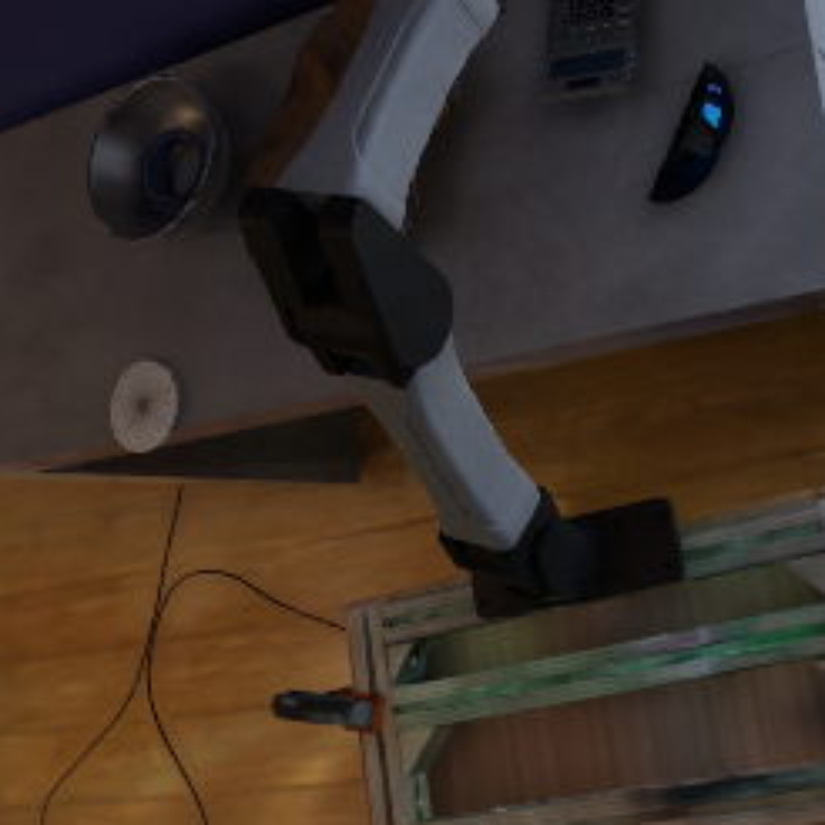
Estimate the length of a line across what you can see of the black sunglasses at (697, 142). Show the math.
Real size ≈ 12.2 cm
Edge pixels: (673, 200), (725, 77)
Size in the image = √((725 - 673)² + (200 - 77)²) = 134 px
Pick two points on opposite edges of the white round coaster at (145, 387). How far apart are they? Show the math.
Real size ≈ 10.4 cm
Edge pixels: (144, 362), (144, 452)
Size in the image = 452 - 362 = 90 px
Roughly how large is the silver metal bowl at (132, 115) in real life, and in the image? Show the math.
Real size ≈ 18.9 cm
Edge pixels: (157, 73), (157, 238)
Size in the image = 238 - 73 = 165 px
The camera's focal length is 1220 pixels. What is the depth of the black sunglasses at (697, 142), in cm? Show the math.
Depth = focal length × real size / size in the image = 1220 × 12.2 / 134 = 111.1 cm
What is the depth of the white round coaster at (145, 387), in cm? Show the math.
Depth = focal length × real size / size in the image = 1220 × 10.4 / 90 = 141.0 cm
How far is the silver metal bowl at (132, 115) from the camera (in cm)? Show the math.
Depth = focal length × real size / size in the image = 1220 × 18.9 / 165 = 139.7 cm
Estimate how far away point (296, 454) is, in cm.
204.9
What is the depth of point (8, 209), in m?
1.599
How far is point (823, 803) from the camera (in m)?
0.911
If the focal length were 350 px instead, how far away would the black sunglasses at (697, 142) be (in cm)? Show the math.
Depth = focal length × real size / size in the image = 350 × 12.2 / 134 = 31.9 cm
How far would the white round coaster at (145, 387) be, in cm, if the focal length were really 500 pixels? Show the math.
Depth = focal length × real size / size in the image = 500 × 10.4 / 90 = 57.8 cm
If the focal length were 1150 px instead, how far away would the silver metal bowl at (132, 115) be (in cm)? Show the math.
Depth = focal length × real size / size in the image = 1150 × 18.9 / 165 = 131.7 cm
